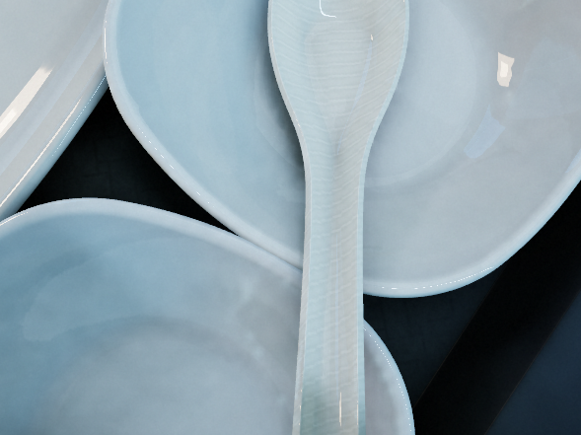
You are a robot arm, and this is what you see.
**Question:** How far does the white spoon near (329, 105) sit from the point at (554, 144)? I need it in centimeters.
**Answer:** I get 6.3 cm.

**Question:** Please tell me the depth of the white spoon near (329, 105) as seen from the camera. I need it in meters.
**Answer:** Around 0.165 m.

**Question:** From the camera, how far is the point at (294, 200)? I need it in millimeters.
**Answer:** Its depth is about 155 mm.

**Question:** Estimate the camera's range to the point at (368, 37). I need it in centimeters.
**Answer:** The depth is 17.1 cm.

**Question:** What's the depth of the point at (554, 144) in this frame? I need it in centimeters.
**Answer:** 14.5 cm or so.

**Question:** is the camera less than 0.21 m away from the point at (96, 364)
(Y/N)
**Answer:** Y.

